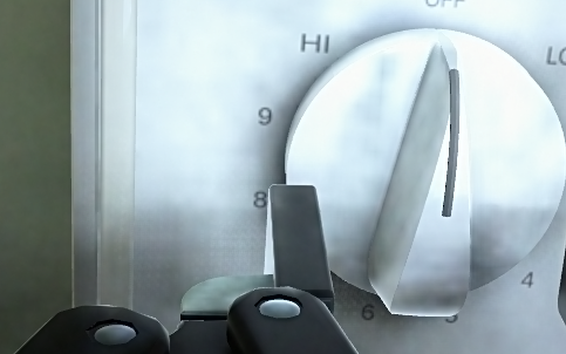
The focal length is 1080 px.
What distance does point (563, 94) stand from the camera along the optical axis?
0.19m

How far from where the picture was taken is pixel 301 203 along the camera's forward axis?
15.7 centimetres

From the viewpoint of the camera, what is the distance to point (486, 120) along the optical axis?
183mm

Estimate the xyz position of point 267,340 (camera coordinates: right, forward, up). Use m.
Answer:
(-0.002, 0.116, -0.017)

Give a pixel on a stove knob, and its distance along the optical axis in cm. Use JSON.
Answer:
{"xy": [432, 215], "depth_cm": 17.2}

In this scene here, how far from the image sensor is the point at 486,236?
192 millimetres

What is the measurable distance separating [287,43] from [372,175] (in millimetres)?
27

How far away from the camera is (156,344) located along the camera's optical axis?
116mm

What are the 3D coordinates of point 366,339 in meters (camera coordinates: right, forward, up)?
(0.016, 0.210, -0.031)

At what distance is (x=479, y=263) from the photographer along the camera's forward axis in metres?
0.19

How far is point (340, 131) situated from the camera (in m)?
0.18

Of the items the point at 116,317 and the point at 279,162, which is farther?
the point at 279,162

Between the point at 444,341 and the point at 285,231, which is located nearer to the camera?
the point at 285,231

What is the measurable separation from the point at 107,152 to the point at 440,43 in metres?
0.06

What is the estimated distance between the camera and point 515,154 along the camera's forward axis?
0.610 ft

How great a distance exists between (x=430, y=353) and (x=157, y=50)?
0.260 ft

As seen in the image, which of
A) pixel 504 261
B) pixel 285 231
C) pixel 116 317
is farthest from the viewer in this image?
pixel 504 261

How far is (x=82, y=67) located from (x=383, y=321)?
7.5cm
